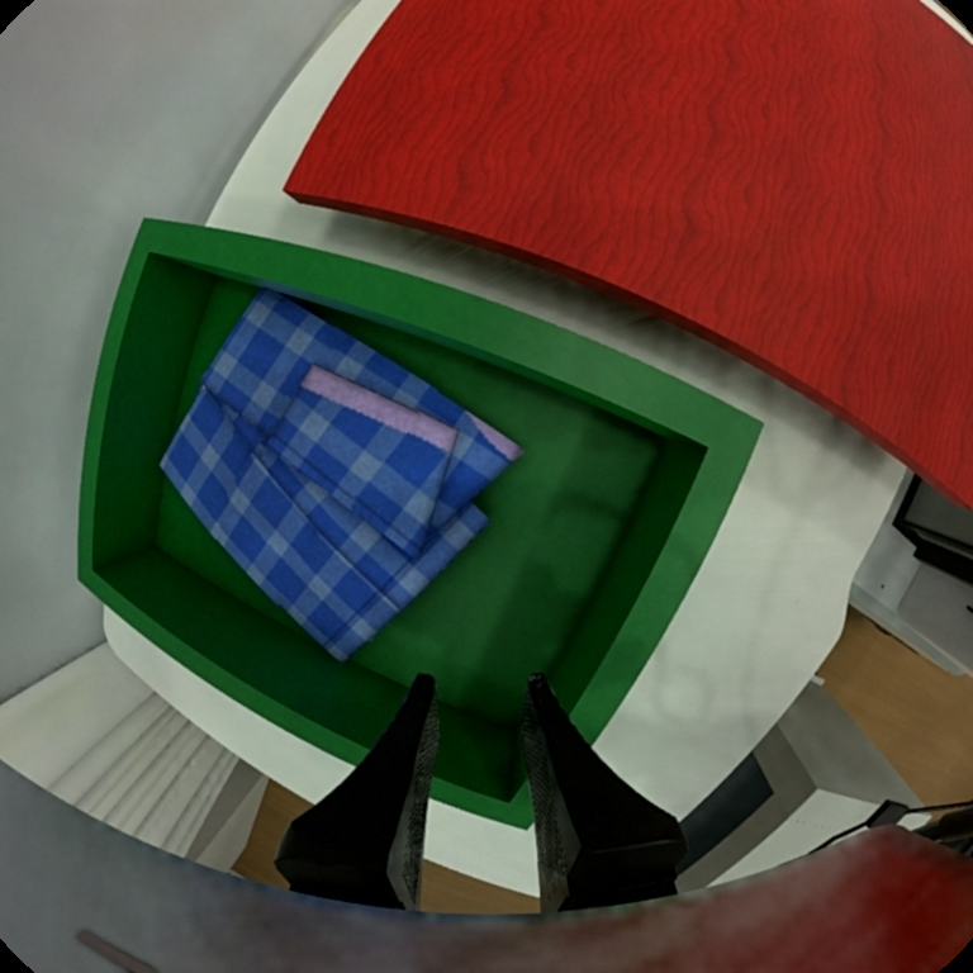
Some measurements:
Only counting the approach direction, the point at (170, 383) is forward of the fingertip plane by 0.19 m.
To point right at the point at (170, 383), I need to shift 0.24 m to the left and 0.08 m up.
The arm's lateral step to align the jaws with the point at (352, 591) is 0.08 m to the left.
From where the picture was taken, the point at (210, 276) is about 0.27 m away.
The lateral shift required before the jaws line up with the point at (210, 276) is 0.20 m to the left.
